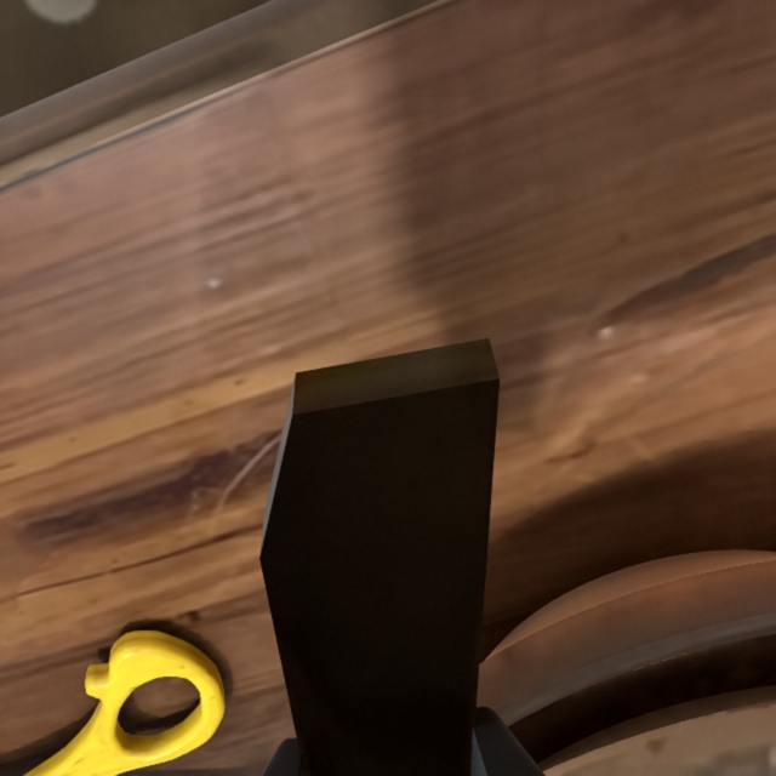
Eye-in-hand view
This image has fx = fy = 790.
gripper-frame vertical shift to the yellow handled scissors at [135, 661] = 2.8 inches down.
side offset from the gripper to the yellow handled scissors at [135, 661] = 2.7 inches left.
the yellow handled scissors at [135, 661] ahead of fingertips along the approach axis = 4.1 inches.
